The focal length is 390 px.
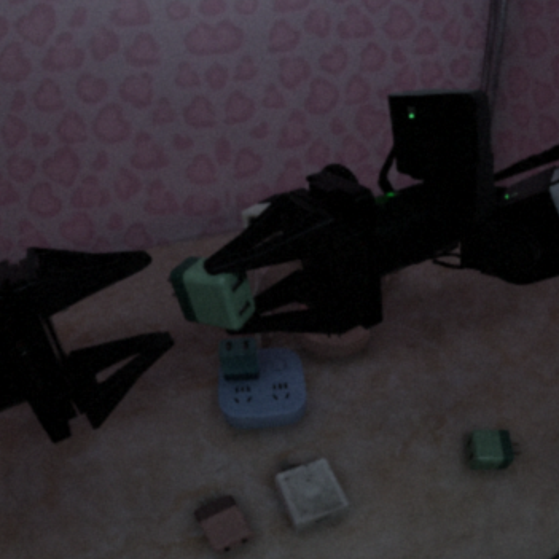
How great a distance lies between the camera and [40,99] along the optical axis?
1.790 feet

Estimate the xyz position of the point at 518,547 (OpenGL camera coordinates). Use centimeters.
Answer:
(22.9, -26.5, -27.2)

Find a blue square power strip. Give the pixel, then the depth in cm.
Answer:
(287, 405), 40.5 cm

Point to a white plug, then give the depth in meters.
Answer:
(298, 492), 0.324 meters

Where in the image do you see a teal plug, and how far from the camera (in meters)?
[233, 362], 0.413 meters

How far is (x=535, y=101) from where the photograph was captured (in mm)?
641

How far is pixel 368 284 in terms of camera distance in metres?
0.26

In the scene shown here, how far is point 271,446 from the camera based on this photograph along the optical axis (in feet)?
1.31

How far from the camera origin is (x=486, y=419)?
1.309 ft

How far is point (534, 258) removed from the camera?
0.680 feet

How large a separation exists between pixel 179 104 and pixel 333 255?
53.1 cm

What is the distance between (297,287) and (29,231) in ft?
2.11

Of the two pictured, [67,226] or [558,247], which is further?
[67,226]

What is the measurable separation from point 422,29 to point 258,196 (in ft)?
1.60

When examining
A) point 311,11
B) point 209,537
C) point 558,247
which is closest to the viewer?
point 558,247

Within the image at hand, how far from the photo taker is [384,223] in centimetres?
25.1

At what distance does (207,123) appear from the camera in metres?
0.67

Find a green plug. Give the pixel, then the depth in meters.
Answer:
(191, 282), 0.240 meters

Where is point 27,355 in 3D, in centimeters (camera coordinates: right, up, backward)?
(-13.4, -4.0, -17.7)

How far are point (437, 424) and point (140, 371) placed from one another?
333mm

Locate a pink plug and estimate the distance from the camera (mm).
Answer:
(217,516), 311 mm

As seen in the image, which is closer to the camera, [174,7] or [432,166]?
[432,166]
